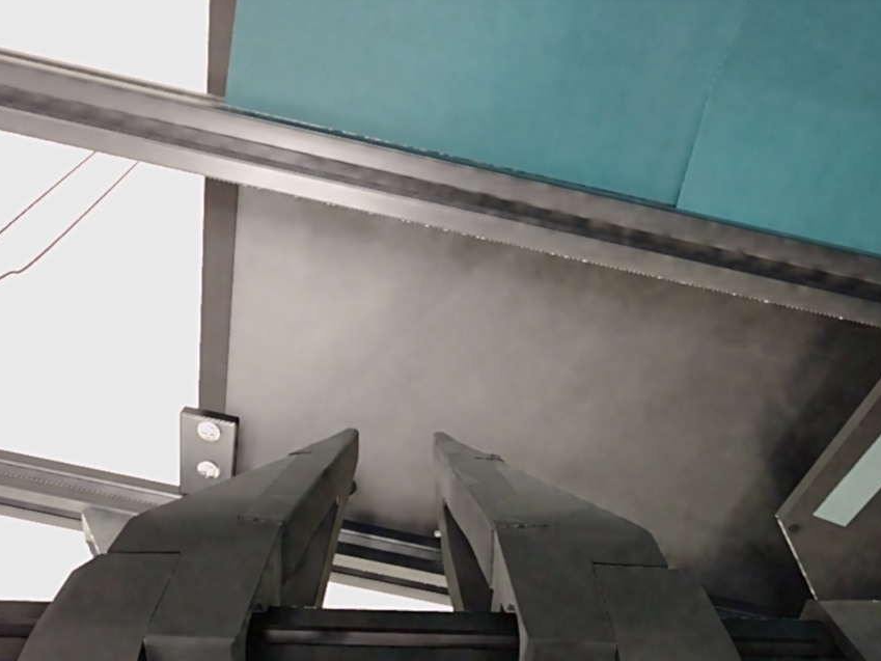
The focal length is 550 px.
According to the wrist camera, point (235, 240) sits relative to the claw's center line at 4.5cm up.
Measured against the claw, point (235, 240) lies left.
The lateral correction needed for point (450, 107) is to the right.
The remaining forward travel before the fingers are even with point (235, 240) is 5.5cm.
